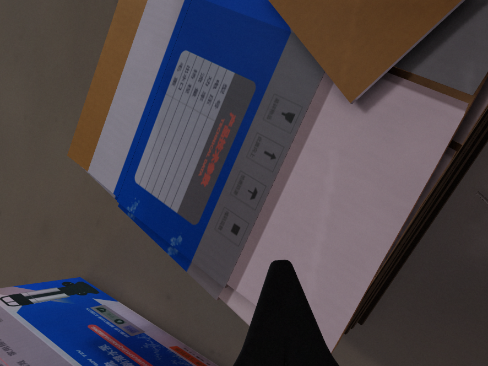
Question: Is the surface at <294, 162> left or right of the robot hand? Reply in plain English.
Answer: From what I can see, right.

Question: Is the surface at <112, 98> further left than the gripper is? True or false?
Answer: true

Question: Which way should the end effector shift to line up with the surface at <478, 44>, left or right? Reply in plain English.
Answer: Right!

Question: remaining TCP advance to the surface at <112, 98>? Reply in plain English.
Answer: The surface at <112, 98>: 37.8 centimeters.

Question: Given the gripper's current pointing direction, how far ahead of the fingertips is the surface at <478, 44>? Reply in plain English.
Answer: Still 22.4 centimeters.

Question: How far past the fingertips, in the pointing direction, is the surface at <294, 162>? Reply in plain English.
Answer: About 22.5 centimeters along the axis.

